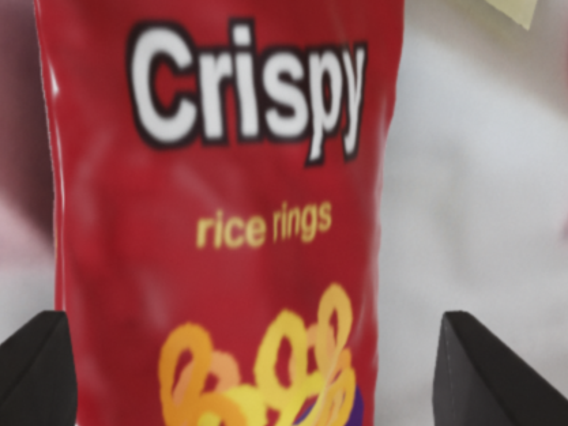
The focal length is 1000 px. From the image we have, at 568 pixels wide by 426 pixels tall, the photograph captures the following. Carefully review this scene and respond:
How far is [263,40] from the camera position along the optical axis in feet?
0.75

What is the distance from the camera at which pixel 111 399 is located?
224mm

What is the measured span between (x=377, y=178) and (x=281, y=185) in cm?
4.1

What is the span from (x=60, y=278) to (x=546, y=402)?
14.5cm

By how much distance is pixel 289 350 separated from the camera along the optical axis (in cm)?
24.7

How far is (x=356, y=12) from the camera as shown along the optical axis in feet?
0.83

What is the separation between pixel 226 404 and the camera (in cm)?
24.9

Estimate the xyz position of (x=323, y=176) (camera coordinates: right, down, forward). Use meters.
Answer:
(0.010, -0.009, 0.244)

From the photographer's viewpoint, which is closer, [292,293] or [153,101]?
[153,101]

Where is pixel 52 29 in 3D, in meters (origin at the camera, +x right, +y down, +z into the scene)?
(-0.047, -0.038, 0.203)

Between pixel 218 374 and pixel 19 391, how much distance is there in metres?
0.15

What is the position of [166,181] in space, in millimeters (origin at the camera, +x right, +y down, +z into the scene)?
(-26, -7, 222)

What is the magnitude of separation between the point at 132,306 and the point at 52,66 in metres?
0.06

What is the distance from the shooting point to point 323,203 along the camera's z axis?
24.7cm

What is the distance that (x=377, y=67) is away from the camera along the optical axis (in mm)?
262

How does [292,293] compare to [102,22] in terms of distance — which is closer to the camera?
[102,22]

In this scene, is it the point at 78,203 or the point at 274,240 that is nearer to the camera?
the point at 78,203

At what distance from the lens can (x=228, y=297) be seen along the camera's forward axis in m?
0.23

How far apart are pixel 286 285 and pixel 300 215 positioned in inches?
0.68

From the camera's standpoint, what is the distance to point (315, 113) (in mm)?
237

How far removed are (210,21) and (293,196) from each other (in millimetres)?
46
